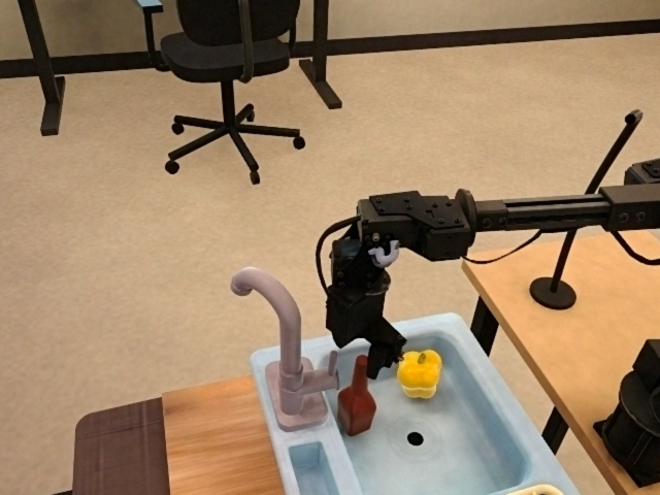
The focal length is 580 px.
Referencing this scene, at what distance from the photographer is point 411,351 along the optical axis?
27.96 inches

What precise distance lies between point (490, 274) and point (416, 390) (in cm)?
36.4

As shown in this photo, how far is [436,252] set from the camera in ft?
1.523

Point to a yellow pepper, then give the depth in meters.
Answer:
[410,373], 0.654 meters

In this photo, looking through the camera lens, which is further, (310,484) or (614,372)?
(614,372)

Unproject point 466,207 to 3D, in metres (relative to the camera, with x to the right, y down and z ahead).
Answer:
(0.111, -0.032, 0.471)

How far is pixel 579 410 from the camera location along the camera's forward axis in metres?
0.760

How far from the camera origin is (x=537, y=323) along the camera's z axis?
34.84 inches

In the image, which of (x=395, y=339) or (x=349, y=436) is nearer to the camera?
(x=395, y=339)

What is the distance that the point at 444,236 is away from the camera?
0.455m

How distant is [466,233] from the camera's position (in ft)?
1.491

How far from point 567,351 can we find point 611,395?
0.084m

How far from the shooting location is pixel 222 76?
218.1 cm

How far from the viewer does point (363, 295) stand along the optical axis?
1.670 feet

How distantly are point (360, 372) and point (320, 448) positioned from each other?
0.085m

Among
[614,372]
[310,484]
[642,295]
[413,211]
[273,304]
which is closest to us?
[413,211]

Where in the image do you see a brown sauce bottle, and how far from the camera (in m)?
(355, 406), 0.619 m

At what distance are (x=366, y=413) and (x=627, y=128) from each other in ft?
1.545

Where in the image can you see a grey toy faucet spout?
(242, 282)

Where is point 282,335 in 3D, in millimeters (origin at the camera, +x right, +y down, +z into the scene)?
(-44, 81, 530)
